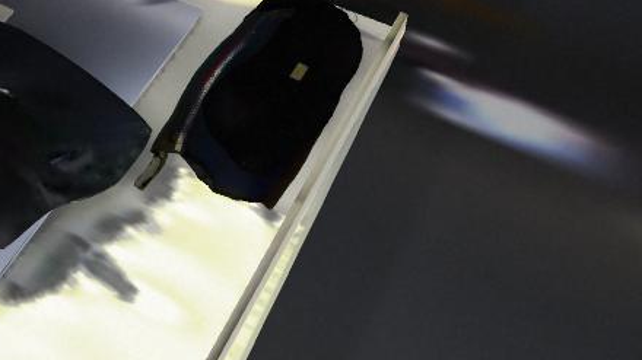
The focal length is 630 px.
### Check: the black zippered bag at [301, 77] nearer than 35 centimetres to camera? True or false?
false

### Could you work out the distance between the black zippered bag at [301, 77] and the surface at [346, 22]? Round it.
about 12 centimetres

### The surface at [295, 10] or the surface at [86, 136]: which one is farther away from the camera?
the surface at [295, 10]

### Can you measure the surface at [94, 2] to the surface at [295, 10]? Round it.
about 28 centimetres

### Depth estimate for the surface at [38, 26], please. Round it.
about 84 centimetres

